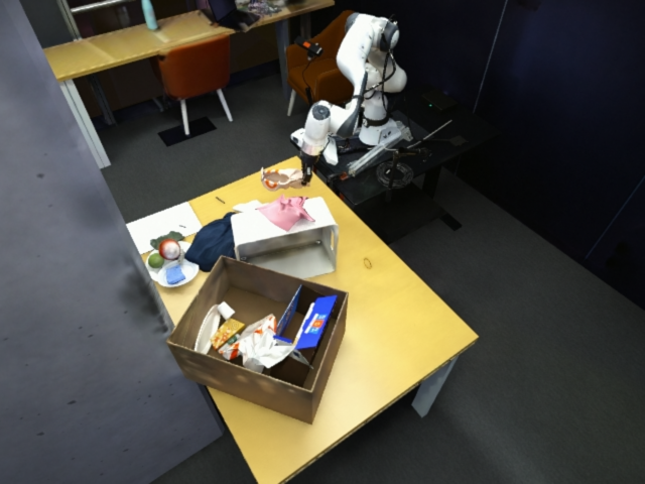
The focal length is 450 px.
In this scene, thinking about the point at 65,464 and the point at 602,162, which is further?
the point at 602,162

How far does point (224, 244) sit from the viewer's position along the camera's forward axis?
5.938 ft

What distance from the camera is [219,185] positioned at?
10.598 feet

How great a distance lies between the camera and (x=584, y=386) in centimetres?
228.7

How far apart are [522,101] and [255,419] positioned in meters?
2.284

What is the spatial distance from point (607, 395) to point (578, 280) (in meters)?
0.722

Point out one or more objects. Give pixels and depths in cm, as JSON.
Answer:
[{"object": "red white ball", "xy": [170, 247], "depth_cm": 177.4}, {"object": "plate", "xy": [203, 339], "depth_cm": 149.3}, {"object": "crumpled bag", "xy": [251, 340], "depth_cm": 140.6}]

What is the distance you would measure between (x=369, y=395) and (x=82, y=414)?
2.968ft

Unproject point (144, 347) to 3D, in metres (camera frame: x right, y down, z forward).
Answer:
(-0.532, 0.315, 1.331)

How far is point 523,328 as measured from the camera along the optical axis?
2.502 m

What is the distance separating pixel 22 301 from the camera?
97.5 cm

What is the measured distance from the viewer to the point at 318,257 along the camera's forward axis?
1.871 meters

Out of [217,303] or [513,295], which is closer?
[217,303]

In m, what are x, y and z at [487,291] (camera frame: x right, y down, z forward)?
(0.984, 0.298, 2.657)

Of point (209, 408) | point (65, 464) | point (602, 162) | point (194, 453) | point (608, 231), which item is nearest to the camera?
point (65, 464)

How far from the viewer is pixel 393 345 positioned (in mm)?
1619

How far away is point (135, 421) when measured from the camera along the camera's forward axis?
1.574m

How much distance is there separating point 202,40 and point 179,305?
209.0cm
